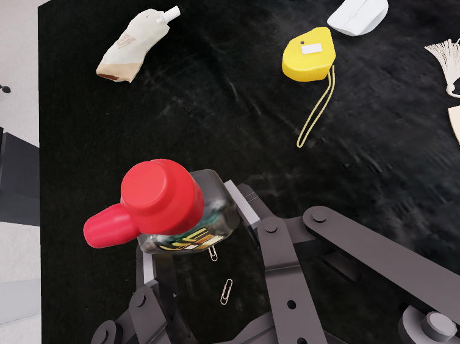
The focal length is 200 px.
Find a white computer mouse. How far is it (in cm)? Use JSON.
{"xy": [344, 22], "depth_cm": 31.3}
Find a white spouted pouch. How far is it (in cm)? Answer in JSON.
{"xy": [143, 27], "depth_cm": 43.0}
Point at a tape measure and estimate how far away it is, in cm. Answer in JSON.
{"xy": [315, 65], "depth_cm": 28.6}
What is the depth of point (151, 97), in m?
0.381
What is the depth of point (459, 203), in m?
0.222
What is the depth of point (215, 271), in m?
0.252
